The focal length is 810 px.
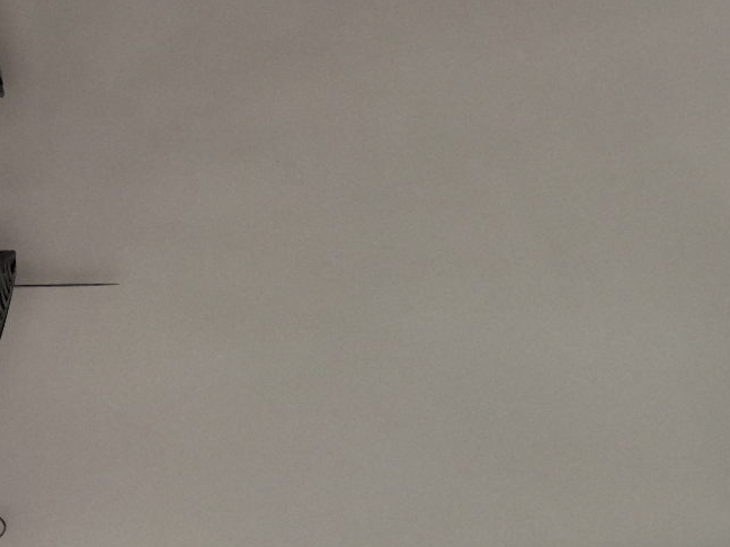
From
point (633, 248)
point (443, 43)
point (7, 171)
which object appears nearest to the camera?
point (7, 171)

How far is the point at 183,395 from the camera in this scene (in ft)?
0.723

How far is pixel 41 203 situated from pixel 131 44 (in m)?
0.048

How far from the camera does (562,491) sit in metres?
0.252

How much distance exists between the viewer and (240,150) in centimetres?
21.7

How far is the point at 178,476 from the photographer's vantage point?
223 mm

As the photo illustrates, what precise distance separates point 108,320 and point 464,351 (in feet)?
0.334

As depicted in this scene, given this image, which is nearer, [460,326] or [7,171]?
[7,171]

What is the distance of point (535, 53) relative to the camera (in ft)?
0.769

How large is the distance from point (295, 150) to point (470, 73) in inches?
2.12

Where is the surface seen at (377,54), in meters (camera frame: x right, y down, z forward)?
(0.003, -0.060, 0.223)

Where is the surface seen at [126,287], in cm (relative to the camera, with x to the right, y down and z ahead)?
(-6.4, 0.4, 21.4)

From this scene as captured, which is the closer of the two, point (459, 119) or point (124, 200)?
point (124, 200)

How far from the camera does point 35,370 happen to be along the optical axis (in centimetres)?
21.0

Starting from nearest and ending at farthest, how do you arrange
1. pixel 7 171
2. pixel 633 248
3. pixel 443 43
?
1. pixel 7 171
2. pixel 443 43
3. pixel 633 248

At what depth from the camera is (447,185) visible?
0.762 ft

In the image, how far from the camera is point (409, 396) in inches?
9.31

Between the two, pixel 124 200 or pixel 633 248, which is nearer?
pixel 124 200

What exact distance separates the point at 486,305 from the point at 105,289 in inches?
4.26

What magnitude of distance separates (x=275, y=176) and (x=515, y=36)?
0.078 metres

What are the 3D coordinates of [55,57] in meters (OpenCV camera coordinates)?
(-0.080, -0.056, 0.203)

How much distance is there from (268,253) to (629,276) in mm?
108

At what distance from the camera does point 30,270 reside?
0.679 feet
